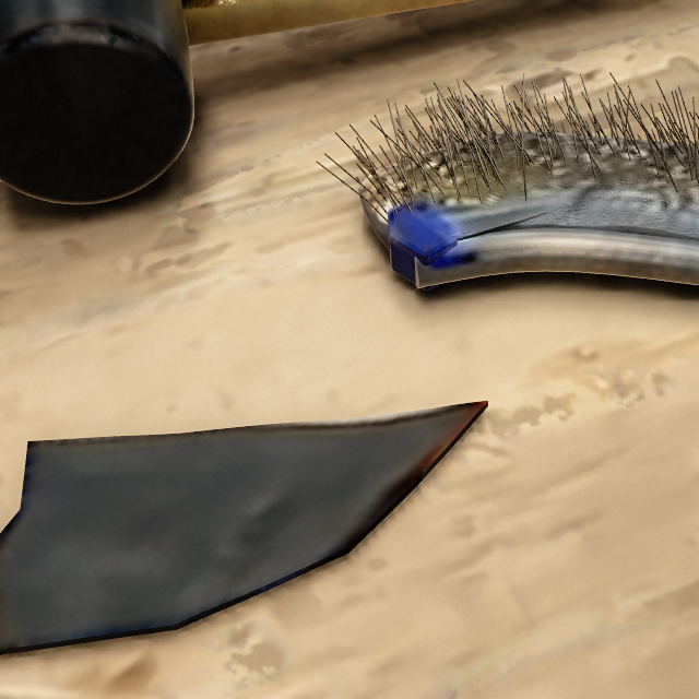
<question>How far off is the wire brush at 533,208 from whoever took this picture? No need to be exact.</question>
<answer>27 cm</answer>
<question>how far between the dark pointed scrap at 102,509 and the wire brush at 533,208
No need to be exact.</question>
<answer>12 cm</answer>
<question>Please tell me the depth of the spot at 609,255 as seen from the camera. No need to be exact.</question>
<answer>26 cm</answer>
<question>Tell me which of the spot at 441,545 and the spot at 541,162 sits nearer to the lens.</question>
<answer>the spot at 441,545</answer>
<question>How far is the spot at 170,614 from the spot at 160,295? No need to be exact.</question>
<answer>9 cm</answer>
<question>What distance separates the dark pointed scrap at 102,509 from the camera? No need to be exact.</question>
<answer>24 cm</answer>
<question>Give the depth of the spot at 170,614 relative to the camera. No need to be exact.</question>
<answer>22 cm</answer>
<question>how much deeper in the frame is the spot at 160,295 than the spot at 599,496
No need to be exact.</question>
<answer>4 cm</answer>
